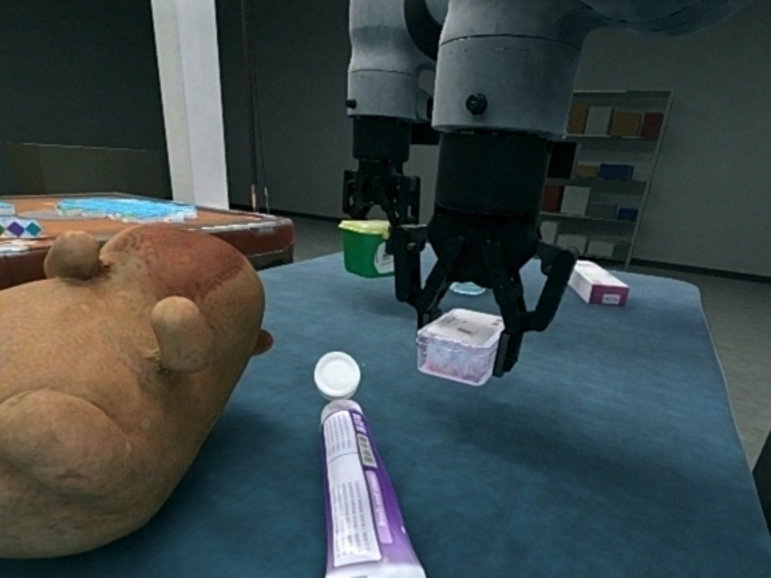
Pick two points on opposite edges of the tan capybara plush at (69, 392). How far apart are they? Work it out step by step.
Real span ≈ 13.1 cm
Endpoints: (17, 286), (137, 529)
Span in the image = sqrt((137 - 17)^2 + (529 - 286)^2) = 271 px
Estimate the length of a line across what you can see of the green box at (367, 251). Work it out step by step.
Real span ≈ 6.0 cm
Endpoints: (366, 232), (369, 277)
Span in the image = sqrt((369 - 366)^2 + (277 - 232)^2) = 45 px
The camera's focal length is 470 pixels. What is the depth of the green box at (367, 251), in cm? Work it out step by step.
Depth = focal length * real span / span in the image = 470 * 6.0 / 45 = 62.7 cm
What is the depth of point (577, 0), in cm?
24.6
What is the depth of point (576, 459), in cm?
34.6
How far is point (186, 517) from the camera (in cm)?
26.7
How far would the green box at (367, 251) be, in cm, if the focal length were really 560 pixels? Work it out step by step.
Depth = focal length * real span / span in the image = 560 * 6.0 / 45 = 74.7 cm
